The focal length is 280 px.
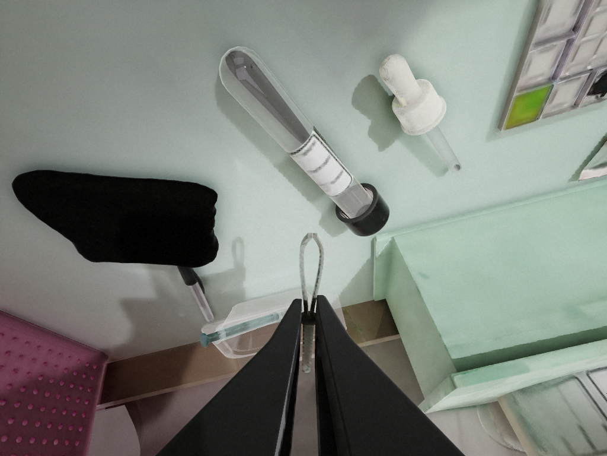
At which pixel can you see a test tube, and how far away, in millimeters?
(332, 178), 158 millimeters

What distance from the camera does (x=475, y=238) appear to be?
22.4 centimetres

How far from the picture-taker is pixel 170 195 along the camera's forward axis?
0.16 meters

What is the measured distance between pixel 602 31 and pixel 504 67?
4.8cm

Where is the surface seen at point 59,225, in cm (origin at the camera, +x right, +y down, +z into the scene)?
(-13.8, -0.2, 15.9)

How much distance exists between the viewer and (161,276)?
9.35 inches

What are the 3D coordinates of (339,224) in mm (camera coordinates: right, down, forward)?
(29, -3, 225)

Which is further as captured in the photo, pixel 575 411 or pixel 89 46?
pixel 575 411

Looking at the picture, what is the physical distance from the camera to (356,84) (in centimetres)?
14.4

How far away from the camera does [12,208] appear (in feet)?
0.54

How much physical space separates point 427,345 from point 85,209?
0.24 metres

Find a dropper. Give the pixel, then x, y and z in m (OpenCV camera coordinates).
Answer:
(419, 114), at (0.056, -0.055, 0.136)

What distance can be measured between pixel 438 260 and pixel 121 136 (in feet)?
0.73

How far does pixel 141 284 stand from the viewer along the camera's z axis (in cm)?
24.1

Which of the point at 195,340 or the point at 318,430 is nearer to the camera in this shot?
the point at 318,430

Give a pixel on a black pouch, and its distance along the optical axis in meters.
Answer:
[166,213], 0.167 meters

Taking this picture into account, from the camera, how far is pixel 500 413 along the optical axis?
25.2cm

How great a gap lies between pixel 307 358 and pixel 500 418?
0.23m

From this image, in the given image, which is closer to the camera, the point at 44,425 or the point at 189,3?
the point at 189,3

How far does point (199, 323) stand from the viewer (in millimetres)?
314
